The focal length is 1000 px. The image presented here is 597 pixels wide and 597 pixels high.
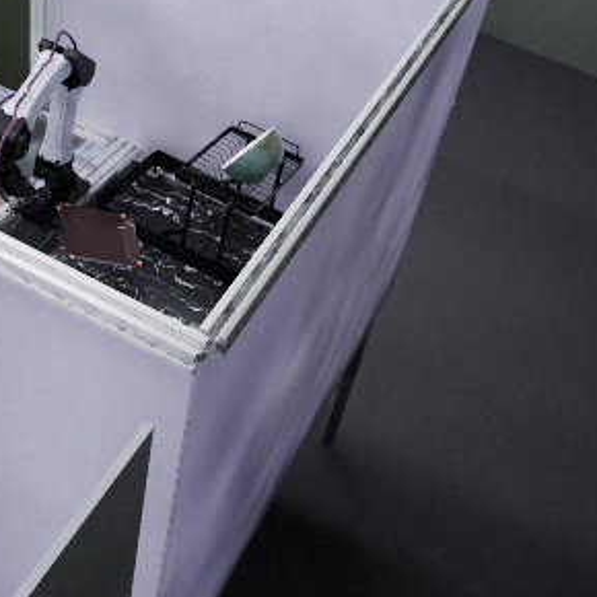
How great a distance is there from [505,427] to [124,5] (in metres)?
1.759

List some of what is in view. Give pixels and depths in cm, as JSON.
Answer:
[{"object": "black rack", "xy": [165, 243], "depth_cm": 234.2}, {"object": "dark brown tray", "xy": [77, 241], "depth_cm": 218.0}]

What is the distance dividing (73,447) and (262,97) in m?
1.354

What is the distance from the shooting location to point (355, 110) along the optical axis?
2.277 metres

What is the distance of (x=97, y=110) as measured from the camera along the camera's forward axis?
2641 mm

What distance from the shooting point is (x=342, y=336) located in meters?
2.051

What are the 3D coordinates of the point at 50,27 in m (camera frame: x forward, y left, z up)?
(2.532, 0.637, 0.696)

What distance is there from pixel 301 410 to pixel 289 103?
794 millimetres

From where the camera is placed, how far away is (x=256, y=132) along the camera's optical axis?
2448 mm

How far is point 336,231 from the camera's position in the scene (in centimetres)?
144.5

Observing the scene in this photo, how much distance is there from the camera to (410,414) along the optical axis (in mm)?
3179

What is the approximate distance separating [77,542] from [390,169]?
99.0cm

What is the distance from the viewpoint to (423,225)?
150.70 inches

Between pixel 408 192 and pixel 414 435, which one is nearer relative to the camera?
pixel 408 192

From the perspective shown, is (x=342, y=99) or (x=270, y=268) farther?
(x=342, y=99)

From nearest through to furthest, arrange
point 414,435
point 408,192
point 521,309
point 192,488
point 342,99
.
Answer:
point 192,488 → point 408,192 → point 342,99 → point 414,435 → point 521,309

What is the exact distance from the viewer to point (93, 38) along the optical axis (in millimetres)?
2495

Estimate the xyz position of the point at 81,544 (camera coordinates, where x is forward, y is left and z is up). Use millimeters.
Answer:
(877, 187, -210)
